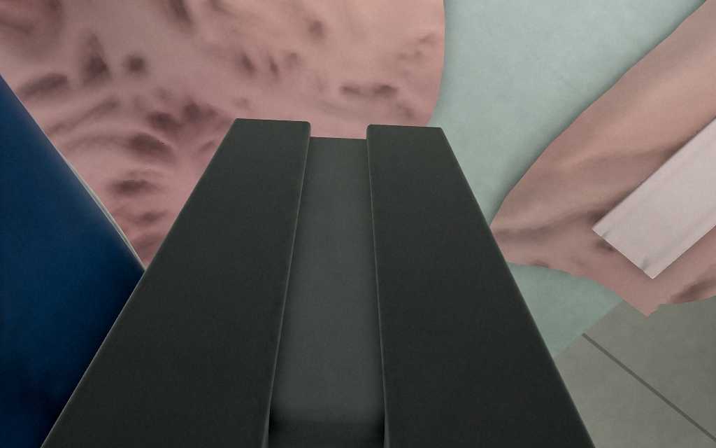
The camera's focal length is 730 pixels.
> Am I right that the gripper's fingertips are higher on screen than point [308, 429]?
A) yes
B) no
A)
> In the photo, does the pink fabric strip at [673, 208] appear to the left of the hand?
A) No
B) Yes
A)
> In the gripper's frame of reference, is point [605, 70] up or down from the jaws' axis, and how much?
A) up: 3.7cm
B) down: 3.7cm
B)
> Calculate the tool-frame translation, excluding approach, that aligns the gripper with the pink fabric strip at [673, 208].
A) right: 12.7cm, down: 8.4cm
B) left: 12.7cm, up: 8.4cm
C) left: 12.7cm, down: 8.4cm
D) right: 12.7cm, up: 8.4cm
A)
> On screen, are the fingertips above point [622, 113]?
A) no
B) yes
A)
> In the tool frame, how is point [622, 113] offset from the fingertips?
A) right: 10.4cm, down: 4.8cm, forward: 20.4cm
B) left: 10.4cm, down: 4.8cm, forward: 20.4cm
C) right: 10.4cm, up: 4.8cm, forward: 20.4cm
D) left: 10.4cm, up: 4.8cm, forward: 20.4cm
A)
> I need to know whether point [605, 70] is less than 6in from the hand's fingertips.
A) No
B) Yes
A)
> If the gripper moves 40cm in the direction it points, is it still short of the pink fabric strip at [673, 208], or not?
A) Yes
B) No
B)
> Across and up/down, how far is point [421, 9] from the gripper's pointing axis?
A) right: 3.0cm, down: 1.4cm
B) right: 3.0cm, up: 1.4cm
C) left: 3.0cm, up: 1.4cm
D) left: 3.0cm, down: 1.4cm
A)
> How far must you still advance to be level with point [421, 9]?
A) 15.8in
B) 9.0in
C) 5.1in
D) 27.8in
B)
